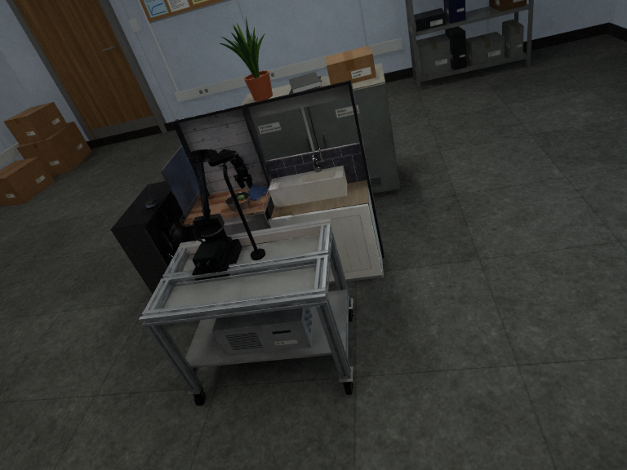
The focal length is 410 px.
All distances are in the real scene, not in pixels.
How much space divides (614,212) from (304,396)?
67.76 inches

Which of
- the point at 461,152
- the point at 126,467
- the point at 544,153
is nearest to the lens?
the point at 126,467

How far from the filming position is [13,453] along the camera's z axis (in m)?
1.744

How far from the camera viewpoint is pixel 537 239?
6.559 ft

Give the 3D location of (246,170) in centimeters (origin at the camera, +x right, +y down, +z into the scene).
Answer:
(-31.1, -30.0, 193.6)

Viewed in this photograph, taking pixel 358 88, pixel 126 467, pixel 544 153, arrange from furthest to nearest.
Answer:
pixel 544 153 → pixel 358 88 → pixel 126 467

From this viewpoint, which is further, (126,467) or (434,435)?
(126,467)

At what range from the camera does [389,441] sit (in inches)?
55.17

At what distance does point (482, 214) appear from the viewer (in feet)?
7.415

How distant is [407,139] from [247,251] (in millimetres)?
2035

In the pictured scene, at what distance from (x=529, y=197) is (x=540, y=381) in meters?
1.177

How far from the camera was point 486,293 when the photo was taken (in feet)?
5.936

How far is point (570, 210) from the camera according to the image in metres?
2.111

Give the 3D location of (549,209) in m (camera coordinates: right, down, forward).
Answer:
(1.228, -0.134, 2.157)

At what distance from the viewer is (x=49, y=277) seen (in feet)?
9.438

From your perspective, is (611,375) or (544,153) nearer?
(611,375)

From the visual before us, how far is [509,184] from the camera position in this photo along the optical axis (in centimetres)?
242.5

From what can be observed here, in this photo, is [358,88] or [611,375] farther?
[358,88]

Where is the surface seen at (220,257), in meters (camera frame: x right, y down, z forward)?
(-0.347, 0.084, 1.548)

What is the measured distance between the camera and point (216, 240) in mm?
1588

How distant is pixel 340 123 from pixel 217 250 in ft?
3.964

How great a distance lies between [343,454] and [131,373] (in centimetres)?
110.5

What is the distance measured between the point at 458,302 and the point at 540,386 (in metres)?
0.471
